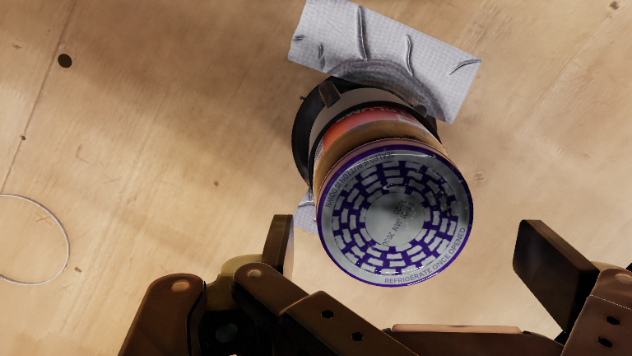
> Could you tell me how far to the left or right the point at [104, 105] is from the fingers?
left: 7.4 inches
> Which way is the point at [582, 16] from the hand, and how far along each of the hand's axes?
right: 5.5 inches, up: 3.3 inches, forward: 5.4 inches
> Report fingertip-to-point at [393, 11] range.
around 6.5 inches
